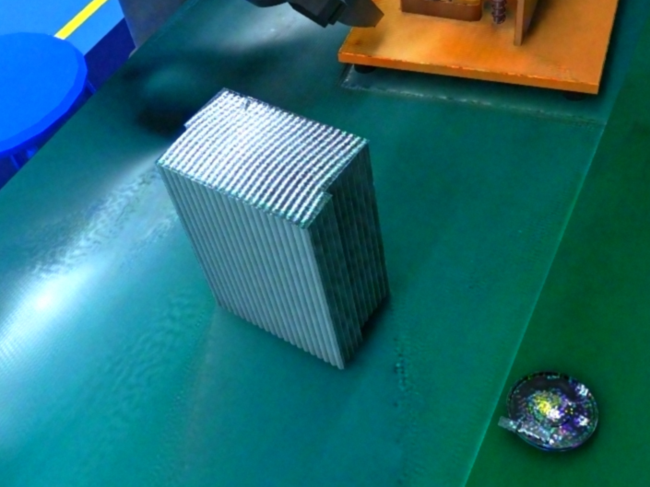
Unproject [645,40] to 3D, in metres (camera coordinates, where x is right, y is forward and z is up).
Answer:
(0.234, 0.568, 0.148)

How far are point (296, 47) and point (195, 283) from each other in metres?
0.24

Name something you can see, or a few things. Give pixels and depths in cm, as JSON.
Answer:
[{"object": "finned block", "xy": [274, 231], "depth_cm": 34.8}]

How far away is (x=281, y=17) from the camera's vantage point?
65.0cm

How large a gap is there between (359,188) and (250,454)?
0.485 ft

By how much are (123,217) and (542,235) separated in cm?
27.3

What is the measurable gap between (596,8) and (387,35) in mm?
152

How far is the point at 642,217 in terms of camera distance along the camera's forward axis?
464 millimetres

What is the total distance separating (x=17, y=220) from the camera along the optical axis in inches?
20.88

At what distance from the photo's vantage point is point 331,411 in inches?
15.99

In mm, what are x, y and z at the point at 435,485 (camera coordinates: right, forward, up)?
(53, 374, -117)

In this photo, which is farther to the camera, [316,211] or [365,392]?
[365,392]

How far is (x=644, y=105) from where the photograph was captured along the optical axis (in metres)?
0.53

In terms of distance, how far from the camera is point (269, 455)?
0.40 m

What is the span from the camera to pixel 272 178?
0.35 meters

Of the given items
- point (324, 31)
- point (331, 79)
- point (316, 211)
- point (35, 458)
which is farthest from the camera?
point (324, 31)

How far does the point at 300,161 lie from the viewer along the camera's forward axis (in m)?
0.36

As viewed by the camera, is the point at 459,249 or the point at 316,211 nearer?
the point at 316,211
